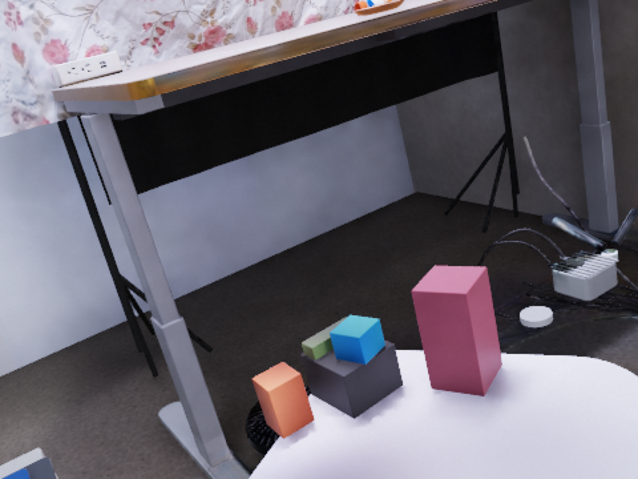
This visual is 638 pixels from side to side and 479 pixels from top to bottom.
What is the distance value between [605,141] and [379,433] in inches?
68.50

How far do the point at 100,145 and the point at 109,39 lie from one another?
18.09 inches

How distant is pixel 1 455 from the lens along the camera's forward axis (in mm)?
1732

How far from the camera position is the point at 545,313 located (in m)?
1.119

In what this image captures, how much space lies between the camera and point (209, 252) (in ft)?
8.331

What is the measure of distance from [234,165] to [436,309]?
6.998ft

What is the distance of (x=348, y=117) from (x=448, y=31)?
490 millimetres

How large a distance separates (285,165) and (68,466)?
1446 millimetres

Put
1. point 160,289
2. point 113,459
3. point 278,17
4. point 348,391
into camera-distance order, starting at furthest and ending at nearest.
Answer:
1. point 278,17
2. point 113,459
3. point 160,289
4. point 348,391

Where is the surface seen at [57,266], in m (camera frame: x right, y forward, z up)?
(-0.908, 2.255, -0.095)

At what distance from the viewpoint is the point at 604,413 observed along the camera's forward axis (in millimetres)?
444

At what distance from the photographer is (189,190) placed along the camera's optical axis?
8.082 ft

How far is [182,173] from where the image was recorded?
5.801 feet

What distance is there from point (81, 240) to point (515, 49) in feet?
5.417

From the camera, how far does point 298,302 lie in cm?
219.1

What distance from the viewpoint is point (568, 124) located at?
2.122 m

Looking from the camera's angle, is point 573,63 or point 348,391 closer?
point 348,391

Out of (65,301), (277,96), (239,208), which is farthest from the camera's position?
(239,208)

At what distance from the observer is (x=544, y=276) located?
194.5 centimetres

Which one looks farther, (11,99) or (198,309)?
(198,309)

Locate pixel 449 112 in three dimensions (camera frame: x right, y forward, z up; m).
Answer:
(0.535, 2.612, 0.519)

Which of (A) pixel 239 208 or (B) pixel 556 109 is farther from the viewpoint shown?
(A) pixel 239 208

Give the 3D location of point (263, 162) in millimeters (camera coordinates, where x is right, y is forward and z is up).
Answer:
(-223, 2609, 310)
